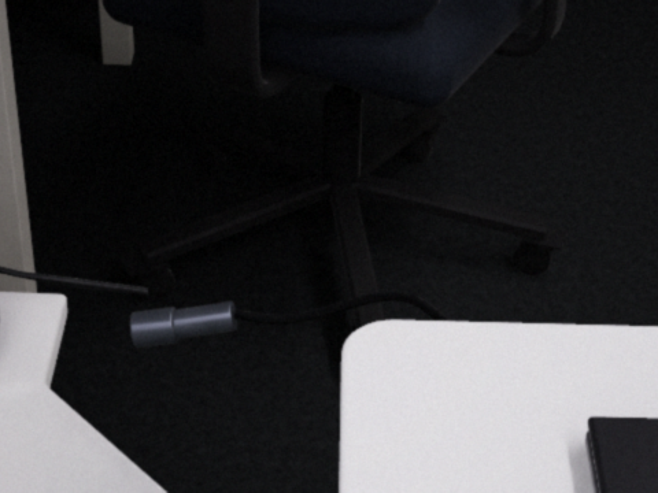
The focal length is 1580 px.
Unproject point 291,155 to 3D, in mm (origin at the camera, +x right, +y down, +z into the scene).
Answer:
(-56, -134, 2323)

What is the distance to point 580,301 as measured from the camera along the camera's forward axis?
2.244m

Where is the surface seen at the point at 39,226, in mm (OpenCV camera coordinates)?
(-435, -30, 2370)

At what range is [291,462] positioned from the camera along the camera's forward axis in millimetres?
1963

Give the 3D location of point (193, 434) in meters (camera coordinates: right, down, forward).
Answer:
(-0.171, 0.239, 2.001)

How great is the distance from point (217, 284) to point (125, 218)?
22.0 centimetres

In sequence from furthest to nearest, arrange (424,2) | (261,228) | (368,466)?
(261,228) > (424,2) > (368,466)

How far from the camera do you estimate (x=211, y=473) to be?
6.379ft

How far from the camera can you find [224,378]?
6.861ft

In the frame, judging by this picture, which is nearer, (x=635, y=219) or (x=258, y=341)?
(x=258, y=341)

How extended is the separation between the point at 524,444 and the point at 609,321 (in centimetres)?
143.4

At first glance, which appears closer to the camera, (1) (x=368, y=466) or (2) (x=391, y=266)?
(1) (x=368, y=466)

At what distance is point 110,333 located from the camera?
85.22 inches

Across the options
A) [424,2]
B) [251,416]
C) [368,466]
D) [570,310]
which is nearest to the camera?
[368,466]

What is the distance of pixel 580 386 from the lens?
2.765ft

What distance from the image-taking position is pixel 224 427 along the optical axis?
2.012 meters

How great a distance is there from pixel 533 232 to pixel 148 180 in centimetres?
63.0

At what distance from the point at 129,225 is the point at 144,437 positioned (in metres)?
0.476

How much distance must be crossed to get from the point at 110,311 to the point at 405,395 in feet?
4.636

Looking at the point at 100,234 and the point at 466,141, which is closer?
the point at 100,234

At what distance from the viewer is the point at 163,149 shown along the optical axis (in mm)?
2554

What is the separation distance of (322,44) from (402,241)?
55.4cm

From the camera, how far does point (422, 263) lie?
2.312 m
